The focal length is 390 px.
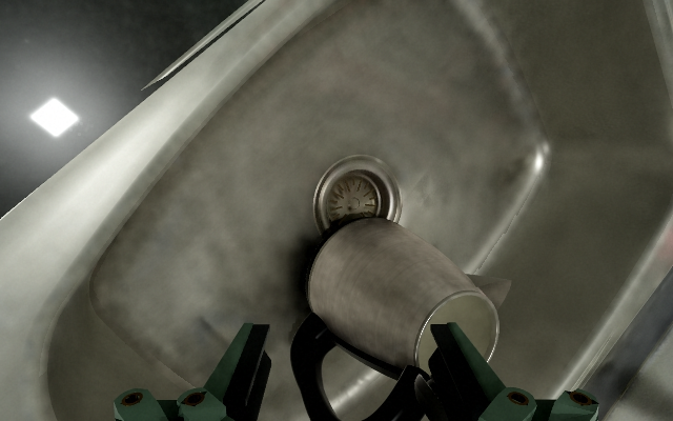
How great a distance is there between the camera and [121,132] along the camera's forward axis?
197mm

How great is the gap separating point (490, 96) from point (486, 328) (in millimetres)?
316

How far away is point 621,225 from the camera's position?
460 mm

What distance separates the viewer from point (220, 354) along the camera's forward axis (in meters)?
0.43

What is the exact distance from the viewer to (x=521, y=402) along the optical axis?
0.404 ft

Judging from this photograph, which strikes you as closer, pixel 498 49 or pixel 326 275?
pixel 326 275

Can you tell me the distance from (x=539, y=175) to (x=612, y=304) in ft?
0.71

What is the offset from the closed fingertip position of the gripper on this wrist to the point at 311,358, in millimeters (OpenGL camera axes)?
(-31, -90, -203)

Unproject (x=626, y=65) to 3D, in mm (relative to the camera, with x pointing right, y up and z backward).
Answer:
(304, 152, -411)

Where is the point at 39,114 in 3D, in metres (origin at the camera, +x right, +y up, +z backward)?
(-0.138, 0.045, -0.182)

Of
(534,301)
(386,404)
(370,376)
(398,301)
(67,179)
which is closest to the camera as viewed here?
(67,179)

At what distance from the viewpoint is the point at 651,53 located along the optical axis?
1.261ft

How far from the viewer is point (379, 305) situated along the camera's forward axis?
336mm

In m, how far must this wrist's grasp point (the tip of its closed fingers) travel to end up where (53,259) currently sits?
0.15

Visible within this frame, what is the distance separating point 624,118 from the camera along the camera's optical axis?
1.490 feet

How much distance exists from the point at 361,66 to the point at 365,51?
17 millimetres

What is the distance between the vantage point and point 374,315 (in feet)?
1.11

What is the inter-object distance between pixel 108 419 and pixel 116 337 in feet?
0.34

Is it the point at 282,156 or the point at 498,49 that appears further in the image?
the point at 498,49

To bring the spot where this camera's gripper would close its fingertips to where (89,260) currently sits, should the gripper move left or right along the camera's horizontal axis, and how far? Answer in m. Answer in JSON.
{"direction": "left", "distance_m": 0.135}

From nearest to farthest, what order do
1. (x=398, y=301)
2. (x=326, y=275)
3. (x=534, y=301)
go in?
1. (x=398, y=301)
2. (x=326, y=275)
3. (x=534, y=301)

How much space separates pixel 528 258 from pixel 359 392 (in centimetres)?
28.4

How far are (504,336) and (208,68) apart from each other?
440 millimetres

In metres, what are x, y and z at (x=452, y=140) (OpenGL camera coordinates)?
(0.154, 0.093, -0.519)

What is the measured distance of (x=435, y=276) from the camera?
33.1cm

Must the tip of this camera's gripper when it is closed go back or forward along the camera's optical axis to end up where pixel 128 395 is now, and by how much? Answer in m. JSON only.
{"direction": "back", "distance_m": 0.069}

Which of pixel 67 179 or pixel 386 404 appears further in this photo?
pixel 386 404
